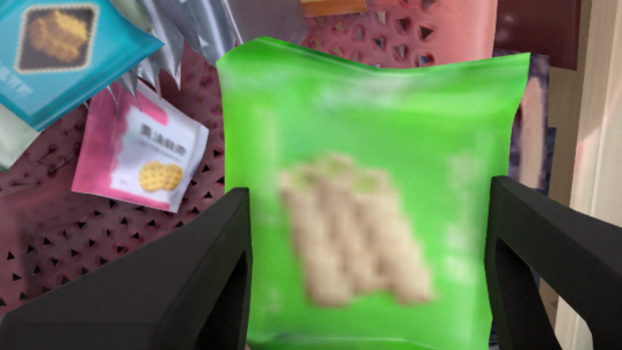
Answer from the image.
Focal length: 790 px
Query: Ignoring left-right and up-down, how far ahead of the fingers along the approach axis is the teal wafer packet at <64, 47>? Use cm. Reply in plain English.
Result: Approximately 14.6 cm.
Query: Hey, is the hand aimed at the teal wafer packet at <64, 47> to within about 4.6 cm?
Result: no
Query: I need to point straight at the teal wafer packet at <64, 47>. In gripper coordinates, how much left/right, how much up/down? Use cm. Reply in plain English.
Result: It's 10.8 cm to the left and 2.8 cm down.
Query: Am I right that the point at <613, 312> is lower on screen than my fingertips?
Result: Yes.
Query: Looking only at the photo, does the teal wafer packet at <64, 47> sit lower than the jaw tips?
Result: No.
